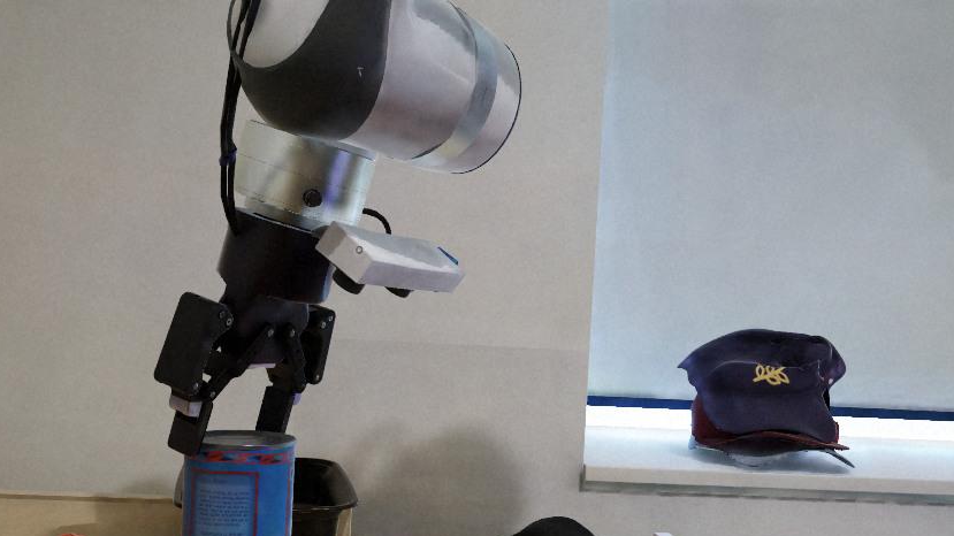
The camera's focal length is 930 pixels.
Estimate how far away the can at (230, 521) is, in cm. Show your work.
Real size ≈ 7.2 cm
Endpoints: (182, 519), (292, 524)
Size in the image = √((292 - 182)² + (524 - 519)²) = 110 px
Distance from the camera = focal length × real size / size in the image = 930 × 7.2 / 110 = 60.9 cm
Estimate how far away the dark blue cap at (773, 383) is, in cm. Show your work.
Real size ≈ 17.8 cm
Endpoints: (687, 374), (829, 390)
Size in the image = √((829 - 687)² + (390 - 374)²) = 143 px
Distance from the camera = focal length × real size / size in the image = 930 × 17.8 / 143 = 115.8 cm
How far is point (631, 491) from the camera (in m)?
1.074
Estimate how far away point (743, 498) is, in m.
1.084
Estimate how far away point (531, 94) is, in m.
1.039
